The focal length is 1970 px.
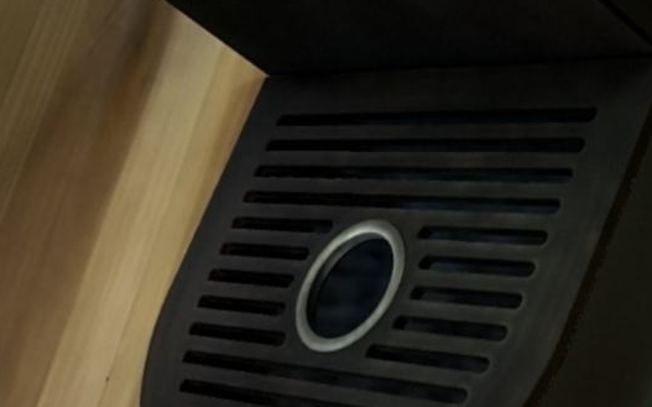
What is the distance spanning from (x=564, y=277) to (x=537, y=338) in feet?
0.039

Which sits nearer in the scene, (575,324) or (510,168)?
(575,324)

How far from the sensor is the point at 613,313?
344mm

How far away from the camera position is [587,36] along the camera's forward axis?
35.9 cm

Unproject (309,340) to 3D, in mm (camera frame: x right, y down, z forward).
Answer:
(-3, 27, 385)

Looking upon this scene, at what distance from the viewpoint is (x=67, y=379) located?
50.4 centimetres

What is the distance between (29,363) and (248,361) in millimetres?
137

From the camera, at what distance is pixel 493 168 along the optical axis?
0.372 metres

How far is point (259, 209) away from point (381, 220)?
0.138 ft

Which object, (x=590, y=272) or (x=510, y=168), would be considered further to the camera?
(x=510, y=168)

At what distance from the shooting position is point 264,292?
40.5cm

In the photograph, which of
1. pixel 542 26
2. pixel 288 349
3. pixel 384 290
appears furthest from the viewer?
pixel 384 290

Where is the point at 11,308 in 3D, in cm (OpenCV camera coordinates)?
(-8.7, 2.9, 54.3)

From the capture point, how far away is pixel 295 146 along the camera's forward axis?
0.449 metres

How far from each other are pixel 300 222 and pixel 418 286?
0.047 m

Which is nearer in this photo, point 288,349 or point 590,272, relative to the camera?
point 590,272

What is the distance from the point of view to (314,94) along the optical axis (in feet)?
1.405

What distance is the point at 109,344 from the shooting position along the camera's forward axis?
0.498 metres

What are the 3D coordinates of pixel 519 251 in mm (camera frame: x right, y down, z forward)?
(35, 9, 355)

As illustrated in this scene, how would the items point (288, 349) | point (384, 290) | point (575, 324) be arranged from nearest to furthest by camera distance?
point (575, 324) < point (288, 349) < point (384, 290)

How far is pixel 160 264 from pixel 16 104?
125 mm

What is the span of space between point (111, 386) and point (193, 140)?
7.1 cm

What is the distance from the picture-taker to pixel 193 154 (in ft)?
1.687
